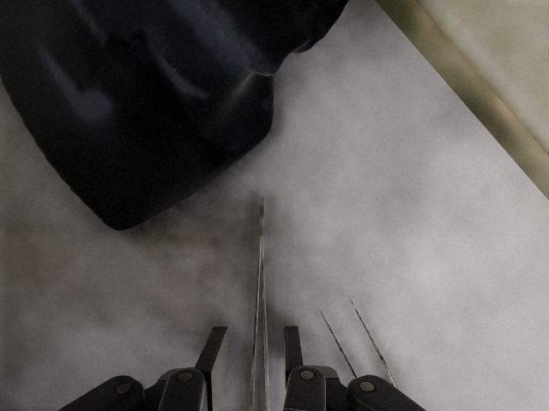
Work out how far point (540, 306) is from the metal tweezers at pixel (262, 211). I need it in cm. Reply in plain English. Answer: 13.7 centimetres
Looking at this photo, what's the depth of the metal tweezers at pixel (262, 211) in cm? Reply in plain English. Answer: Depth: 14.6 centimetres.
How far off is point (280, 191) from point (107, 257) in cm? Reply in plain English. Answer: It comes to 8.8 centimetres.
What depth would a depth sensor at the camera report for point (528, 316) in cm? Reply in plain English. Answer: That's 15.5 centimetres.
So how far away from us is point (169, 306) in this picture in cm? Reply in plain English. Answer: It's 15.8 centimetres away.
